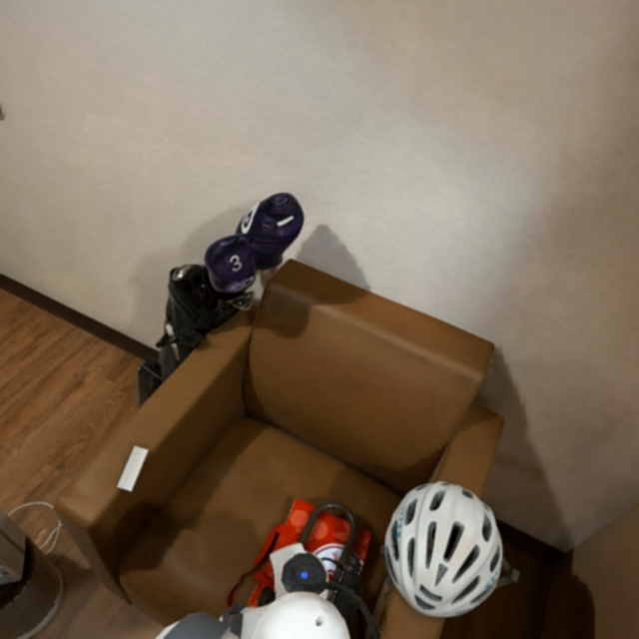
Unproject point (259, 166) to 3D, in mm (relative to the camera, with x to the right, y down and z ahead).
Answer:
(-140, -356, 1187)

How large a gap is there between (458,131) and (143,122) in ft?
2.553

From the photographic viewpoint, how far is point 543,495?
1501 mm

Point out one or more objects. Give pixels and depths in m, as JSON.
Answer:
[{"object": "black lock", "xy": [305, 534], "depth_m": 1.155}, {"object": "white bicycle helmet", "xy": [482, 545], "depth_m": 0.912}]

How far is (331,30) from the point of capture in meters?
0.915

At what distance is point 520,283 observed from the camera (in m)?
1.075

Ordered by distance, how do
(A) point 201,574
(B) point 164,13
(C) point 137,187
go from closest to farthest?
(B) point 164,13 < (A) point 201,574 < (C) point 137,187

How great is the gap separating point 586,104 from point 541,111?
0.066 meters

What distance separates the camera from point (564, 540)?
1599 millimetres

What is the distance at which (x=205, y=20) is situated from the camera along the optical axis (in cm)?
101.2

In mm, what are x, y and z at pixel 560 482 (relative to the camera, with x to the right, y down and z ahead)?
(676, 457, 1430)

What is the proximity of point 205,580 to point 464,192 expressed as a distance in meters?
0.997

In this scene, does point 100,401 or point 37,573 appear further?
point 100,401

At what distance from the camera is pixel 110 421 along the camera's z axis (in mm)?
1885

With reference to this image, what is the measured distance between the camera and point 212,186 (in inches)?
51.00

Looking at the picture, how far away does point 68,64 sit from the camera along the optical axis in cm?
124.8

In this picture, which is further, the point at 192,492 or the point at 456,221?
the point at 192,492

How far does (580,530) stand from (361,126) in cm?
133.8
